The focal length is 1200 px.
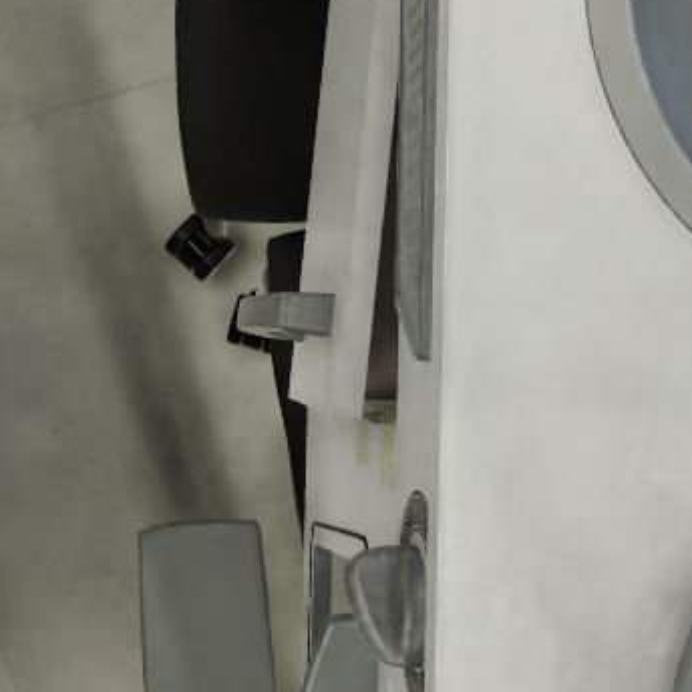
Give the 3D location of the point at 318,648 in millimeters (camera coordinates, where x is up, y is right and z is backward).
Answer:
(-99, -9, -391)

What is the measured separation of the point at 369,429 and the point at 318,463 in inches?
6.68

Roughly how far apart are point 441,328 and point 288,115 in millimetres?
442

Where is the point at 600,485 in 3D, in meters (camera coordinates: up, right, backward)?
(-0.034, 0.061, -0.286)

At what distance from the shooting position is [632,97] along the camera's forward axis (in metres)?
0.287

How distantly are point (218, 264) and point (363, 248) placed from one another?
757mm

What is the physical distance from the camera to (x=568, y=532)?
11.22 inches

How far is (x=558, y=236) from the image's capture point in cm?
28.6

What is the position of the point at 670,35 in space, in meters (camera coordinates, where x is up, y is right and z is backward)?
(0.090, 0.095, -0.352)

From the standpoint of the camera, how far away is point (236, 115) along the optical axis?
0.703 m

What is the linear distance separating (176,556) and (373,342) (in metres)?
0.129

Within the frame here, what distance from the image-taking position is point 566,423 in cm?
28.5

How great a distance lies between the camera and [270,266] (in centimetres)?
73.9

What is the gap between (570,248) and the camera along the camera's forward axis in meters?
0.286

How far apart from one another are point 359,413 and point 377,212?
0.062m

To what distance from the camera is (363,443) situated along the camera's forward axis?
0.439 metres

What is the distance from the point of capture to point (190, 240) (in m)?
1.109
